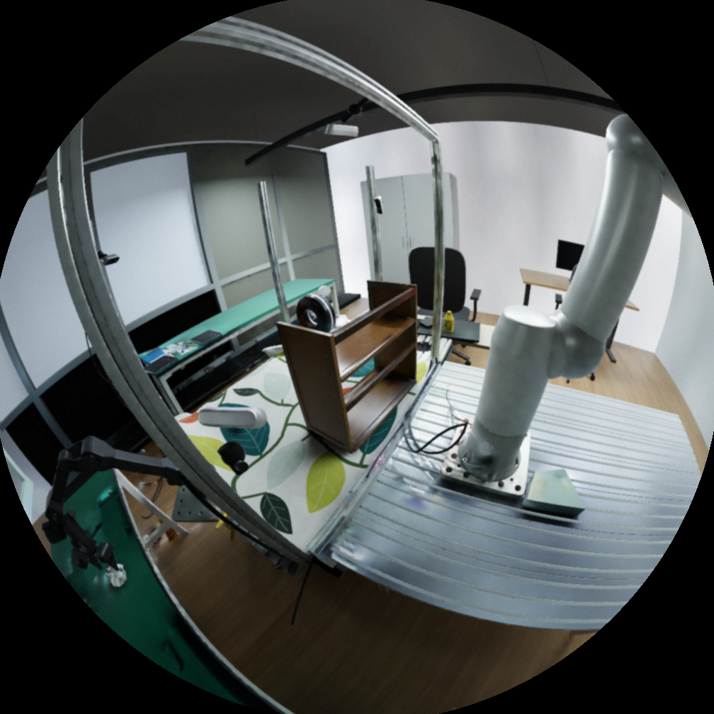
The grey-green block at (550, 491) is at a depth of 39.2 cm.
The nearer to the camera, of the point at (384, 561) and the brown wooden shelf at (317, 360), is the point at (384, 561).
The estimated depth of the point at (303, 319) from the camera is 135.3 cm.
